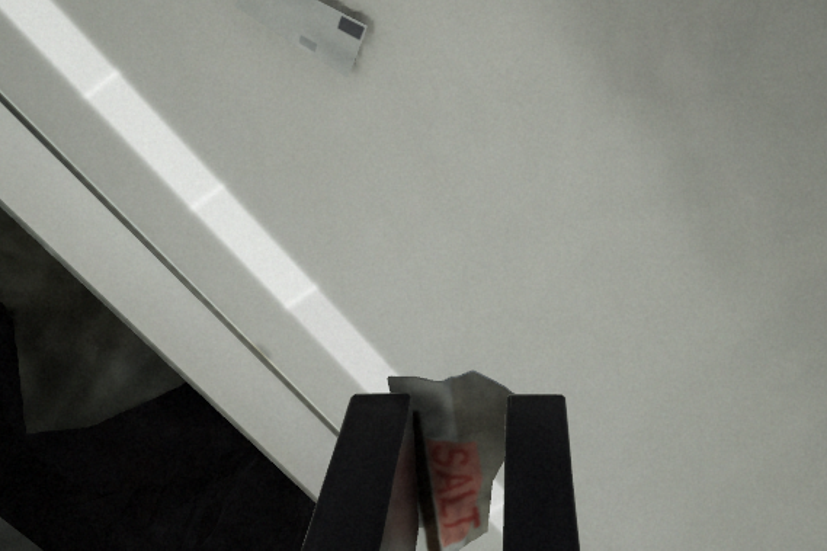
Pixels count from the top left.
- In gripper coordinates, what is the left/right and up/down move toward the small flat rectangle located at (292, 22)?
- Left 1.3 inches, up 1.6 inches.
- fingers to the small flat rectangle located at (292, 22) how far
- 3.5 inches.
